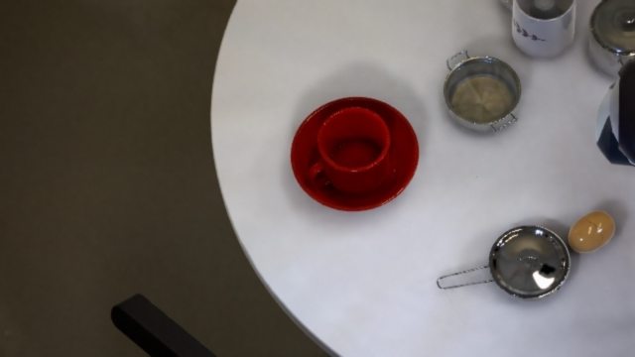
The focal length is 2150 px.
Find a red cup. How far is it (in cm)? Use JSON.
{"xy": [345, 159], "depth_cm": 278.1}
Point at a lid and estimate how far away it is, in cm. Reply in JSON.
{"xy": [517, 266], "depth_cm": 267.4}
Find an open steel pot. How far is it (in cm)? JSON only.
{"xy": [481, 105], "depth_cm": 280.8}
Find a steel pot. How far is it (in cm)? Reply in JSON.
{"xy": [608, 65], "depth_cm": 278.7}
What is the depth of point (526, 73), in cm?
282.6
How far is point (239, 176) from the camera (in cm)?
279.0
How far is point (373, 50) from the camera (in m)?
2.859
